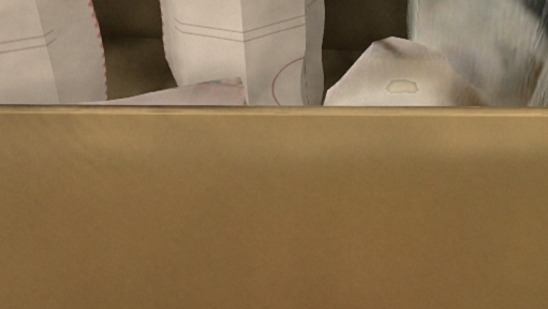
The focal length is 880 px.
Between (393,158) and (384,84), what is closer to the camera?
(393,158)

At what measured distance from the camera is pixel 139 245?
0.188m

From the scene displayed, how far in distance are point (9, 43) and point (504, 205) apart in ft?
0.524

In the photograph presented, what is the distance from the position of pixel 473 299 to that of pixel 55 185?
88mm

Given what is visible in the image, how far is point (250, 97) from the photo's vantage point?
0.903 feet

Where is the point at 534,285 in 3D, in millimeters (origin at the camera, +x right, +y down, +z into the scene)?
(52, 26, 175)

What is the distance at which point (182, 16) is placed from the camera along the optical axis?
0.261 metres

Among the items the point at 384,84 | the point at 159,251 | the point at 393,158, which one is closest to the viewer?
the point at 393,158

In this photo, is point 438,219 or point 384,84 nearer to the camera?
point 438,219

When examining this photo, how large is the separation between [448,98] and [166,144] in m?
0.097

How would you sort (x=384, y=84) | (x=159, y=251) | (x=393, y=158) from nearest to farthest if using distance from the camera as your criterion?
(x=393, y=158) → (x=159, y=251) → (x=384, y=84)

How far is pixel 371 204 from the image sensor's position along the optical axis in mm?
170

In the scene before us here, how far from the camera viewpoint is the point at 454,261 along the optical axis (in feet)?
0.574

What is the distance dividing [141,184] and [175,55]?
0.105 m

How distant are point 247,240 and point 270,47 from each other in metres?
0.098

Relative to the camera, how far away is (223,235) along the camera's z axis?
7.16 inches

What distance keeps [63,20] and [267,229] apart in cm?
12.1

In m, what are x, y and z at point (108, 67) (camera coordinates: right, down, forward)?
(-0.064, -0.034, 0.342)

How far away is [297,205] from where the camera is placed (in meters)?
0.173

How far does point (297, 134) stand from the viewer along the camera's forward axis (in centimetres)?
16.3

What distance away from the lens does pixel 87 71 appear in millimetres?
281

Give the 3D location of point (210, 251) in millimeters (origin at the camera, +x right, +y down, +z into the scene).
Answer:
(-13, 20, 185)
